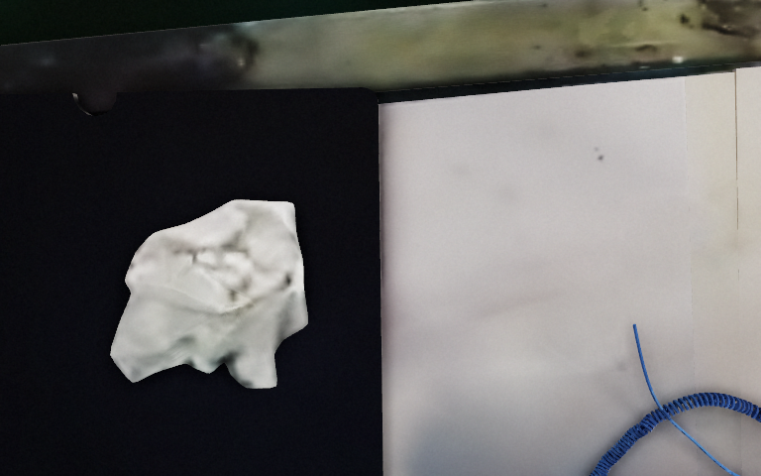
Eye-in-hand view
Roughly how far is the white rag at (240, 316) from the blue coiled cord at (605, 463) in the actual scene? (Unit: metres)
0.271

open gripper how much for the white rag? (Unit: metres)
0.120

